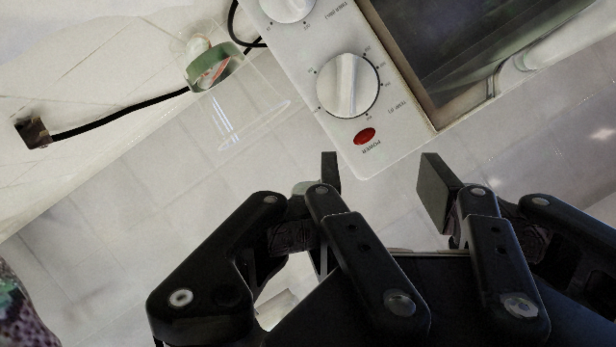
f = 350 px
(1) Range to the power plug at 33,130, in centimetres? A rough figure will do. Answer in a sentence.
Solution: The z-distance from the camera to the power plug at 33,130 is 30 cm.
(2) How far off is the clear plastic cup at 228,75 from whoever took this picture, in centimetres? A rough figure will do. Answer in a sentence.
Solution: The z-distance from the camera to the clear plastic cup at 228,75 is 33 cm.
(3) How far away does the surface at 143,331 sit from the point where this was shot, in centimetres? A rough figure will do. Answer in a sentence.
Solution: The surface at 143,331 sits 59 cm from the camera.
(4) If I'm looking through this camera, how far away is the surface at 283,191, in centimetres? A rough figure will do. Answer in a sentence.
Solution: The camera sees the surface at 283,191 at a depth of 55 cm.
